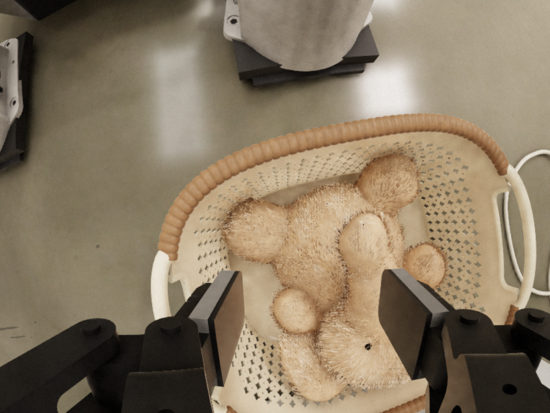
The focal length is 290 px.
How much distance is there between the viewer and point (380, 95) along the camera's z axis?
33.3cm

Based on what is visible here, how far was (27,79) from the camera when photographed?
30.2 centimetres

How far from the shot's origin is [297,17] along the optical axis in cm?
21.9

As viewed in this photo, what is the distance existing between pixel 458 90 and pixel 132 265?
0.507 m

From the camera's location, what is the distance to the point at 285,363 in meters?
0.238

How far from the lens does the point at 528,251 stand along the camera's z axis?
7.07 inches

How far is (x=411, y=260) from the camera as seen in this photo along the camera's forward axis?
237 mm

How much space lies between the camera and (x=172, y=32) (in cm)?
32.2

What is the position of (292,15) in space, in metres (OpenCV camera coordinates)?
(0.014, -0.170, 0.217)

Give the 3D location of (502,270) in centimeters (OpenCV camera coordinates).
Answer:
(21.4, 6.3, 20.8)

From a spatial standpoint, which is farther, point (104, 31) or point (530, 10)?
point (530, 10)

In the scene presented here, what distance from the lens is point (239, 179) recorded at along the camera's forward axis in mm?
207

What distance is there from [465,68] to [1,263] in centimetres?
79.8

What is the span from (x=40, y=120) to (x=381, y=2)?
535mm

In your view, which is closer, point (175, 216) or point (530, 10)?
point (175, 216)

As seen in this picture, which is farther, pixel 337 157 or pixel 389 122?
pixel 337 157

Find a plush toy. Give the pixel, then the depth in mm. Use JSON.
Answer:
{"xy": [319, 244], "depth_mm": 237}

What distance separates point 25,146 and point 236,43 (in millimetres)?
347
